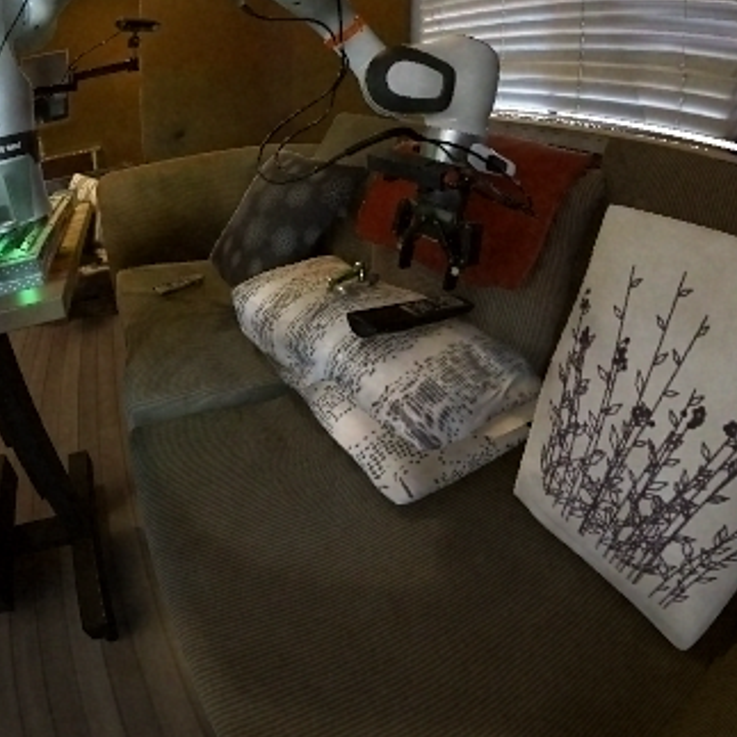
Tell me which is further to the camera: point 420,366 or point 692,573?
point 420,366

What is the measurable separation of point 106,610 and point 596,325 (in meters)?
1.02

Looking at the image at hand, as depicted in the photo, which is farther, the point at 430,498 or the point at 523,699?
the point at 430,498

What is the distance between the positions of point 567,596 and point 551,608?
0.03 metres

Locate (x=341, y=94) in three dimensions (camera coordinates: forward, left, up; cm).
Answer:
(186.7, 15.1, 128.9)

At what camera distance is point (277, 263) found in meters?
1.10

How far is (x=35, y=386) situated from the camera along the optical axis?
60.79 inches

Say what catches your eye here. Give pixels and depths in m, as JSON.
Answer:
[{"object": "black remote control", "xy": [409, 311], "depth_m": 0.660}, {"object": "white pillow", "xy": [658, 473], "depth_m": 0.367}]

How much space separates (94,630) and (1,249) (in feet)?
2.43

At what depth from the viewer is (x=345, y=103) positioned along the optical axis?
185.7 cm

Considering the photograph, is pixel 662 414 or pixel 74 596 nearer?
pixel 662 414

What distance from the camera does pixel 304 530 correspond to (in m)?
0.56

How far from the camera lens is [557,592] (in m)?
0.47

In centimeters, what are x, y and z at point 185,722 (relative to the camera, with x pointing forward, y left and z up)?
(66.6, 36.9, -71.6)

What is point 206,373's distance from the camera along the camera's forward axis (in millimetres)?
817

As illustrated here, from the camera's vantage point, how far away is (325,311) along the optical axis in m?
0.70

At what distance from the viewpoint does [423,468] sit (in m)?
0.59

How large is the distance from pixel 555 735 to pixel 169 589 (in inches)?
17.66
